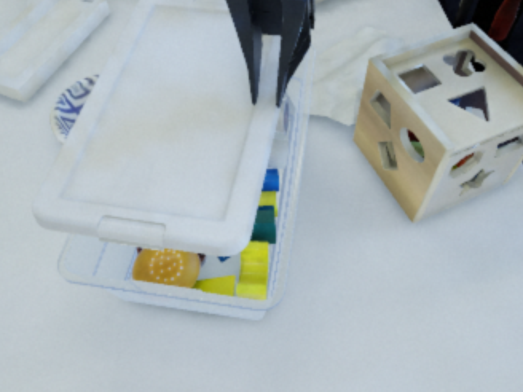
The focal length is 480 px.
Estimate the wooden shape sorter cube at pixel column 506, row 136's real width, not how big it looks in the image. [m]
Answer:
0.194 m
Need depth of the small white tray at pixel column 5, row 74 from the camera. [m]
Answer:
0.712 m
